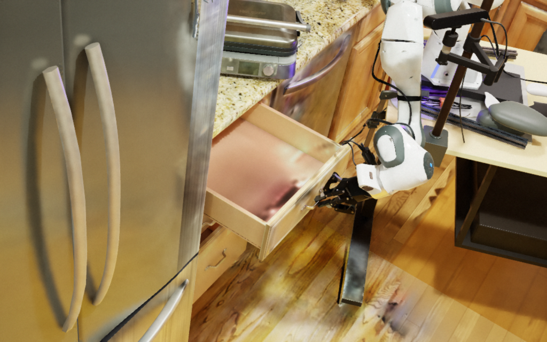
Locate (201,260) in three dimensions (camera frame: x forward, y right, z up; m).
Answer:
(2.431, -0.240, -0.297)

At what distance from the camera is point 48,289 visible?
144.4cm

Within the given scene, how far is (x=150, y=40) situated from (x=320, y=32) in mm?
1272

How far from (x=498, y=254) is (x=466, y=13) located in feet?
3.55

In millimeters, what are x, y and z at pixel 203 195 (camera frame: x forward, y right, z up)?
(1859, -177, -63)

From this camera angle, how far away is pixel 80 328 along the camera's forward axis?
1656 millimetres

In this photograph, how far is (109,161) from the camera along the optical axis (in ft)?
4.25

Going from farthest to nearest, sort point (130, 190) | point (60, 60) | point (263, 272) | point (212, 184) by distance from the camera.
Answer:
1. point (263, 272)
2. point (212, 184)
3. point (130, 190)
4. point (60, 60)

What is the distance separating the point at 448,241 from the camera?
313.8cm

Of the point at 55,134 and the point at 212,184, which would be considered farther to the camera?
the point at 212,184

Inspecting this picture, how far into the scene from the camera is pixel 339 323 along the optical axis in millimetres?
2739

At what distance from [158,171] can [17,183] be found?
422mm

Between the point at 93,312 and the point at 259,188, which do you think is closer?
the point at 93,312

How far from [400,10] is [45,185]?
3.368 feet

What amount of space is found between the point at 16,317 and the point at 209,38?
0.66 m

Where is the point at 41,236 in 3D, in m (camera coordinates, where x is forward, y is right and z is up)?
(1.333, -0.422, -0.120)

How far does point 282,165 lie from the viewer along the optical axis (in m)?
2.26

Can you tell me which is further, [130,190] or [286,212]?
[286,212]

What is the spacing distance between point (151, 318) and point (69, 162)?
2.809ft

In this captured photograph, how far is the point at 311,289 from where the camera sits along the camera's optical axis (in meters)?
2.83

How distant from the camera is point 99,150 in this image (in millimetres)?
1361

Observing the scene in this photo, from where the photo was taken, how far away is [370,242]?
120.51 inches

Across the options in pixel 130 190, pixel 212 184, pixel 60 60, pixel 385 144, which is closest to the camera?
pixel 60 60
